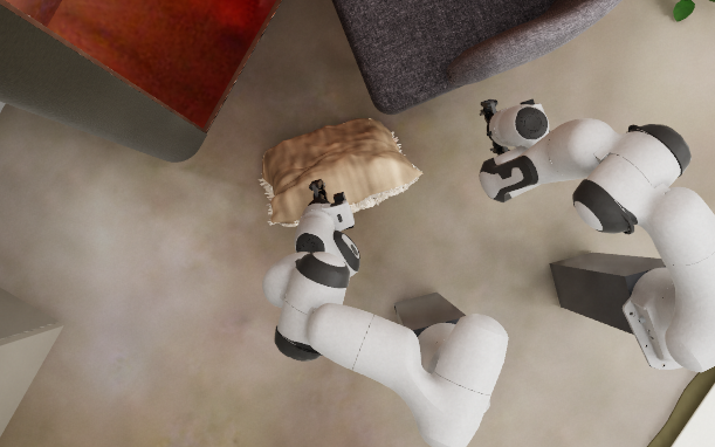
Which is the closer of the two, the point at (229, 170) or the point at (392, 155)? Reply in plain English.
The nearer to the camera, of the point at (229, 170) and the point at (392, 155), is the point at (392, 155).
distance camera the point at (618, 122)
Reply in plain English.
From the lens, the point at (618, 122) is about 2.62 m away.
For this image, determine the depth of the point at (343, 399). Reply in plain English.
Relative to the camera, the point at (343, 399) sits at a depth of 2.61 m.
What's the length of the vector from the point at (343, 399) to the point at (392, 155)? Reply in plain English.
Taking depth into account, the point at (343, 399) and the point at (392, 155) are 0.82 m apart.
